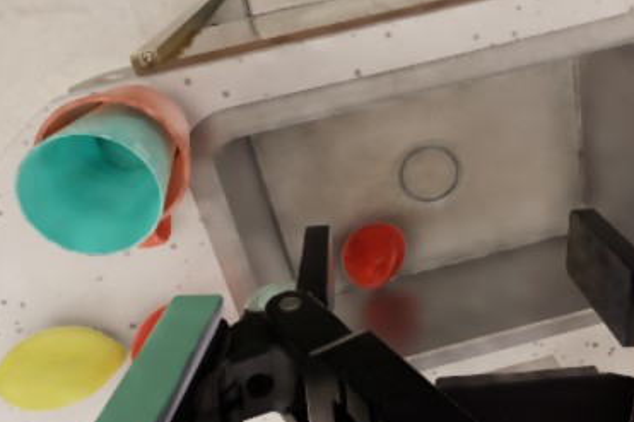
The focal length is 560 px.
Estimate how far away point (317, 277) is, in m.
0.131
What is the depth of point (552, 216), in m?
0.391
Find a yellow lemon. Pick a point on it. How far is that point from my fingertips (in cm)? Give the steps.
Where the fingertips would meet: at (446, 230), depth ≈ 17.2 cm
Yellow lemon: at (28, 383), depth ≈ 26.1 cm
Forward = object depth − fingertip depth = 26.1 − 17.2 = 8.9 cm
Right of the fingertips ≈ -18.3 cm
Down from the fingertips ≈ 8.2 cm
Total distance = √(forward² + right² + down²) = √(8.9² + (-18.3)² + 8.2²) = 21.9 cm
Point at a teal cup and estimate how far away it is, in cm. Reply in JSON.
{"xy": [108, 169], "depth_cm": 25.2}
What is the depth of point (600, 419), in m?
0.085
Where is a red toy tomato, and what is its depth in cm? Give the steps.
Location: (385, 253)
Edges: (357, 286), (388, 224)
Span in the image = √((388 − 357)² + (286 − 224)²) = 69 px
True span ≈ 4.5 cm
Depth = focal length × true span ÷ span in the image = 560 × 4.5 ÷ 69 = 36.5 cm
